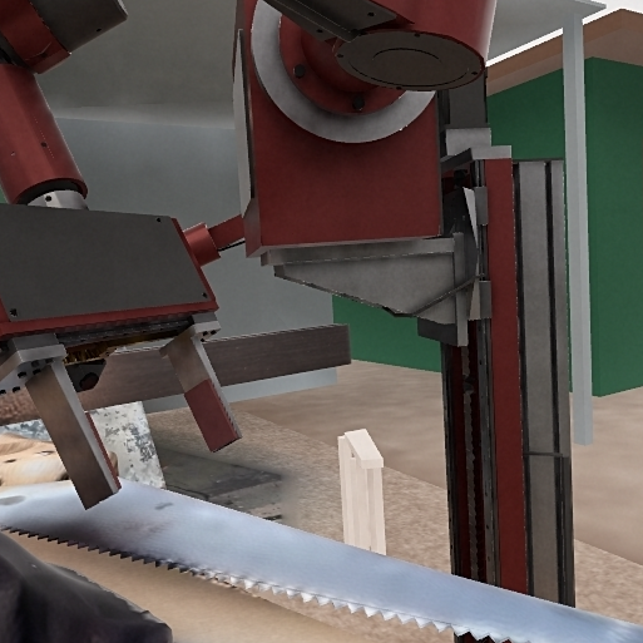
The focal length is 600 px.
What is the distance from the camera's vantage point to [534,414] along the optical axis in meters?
0.75

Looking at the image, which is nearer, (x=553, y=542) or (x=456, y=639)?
(x=553, y=542)

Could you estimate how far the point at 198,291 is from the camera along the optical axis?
39.4cm

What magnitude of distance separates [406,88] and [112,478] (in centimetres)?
28.2

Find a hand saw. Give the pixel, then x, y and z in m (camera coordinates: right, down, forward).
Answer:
(3, 478), at (-0.220, 0.108, 0.403)

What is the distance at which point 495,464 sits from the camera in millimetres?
718

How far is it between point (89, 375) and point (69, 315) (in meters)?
0.07

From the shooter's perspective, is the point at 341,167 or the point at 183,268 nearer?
the point at 183,268

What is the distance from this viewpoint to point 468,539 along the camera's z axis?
2.778 feet

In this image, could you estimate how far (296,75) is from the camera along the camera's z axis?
513 mm

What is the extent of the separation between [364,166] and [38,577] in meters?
0.45

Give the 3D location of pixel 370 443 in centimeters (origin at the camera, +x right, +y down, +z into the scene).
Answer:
(15.9, 40.1, 198.2)

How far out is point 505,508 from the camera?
0.72 metres

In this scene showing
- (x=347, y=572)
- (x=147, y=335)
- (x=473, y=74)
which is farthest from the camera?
(x=147, y=335)

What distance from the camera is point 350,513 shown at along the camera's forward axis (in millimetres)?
2186

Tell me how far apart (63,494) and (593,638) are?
314 millimetres

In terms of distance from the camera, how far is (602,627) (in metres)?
0.24

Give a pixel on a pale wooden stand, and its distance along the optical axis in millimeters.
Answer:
[370, 503], 1934 millimeters

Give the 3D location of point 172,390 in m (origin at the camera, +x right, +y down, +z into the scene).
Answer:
(-0.203, 0.094, 0.806)
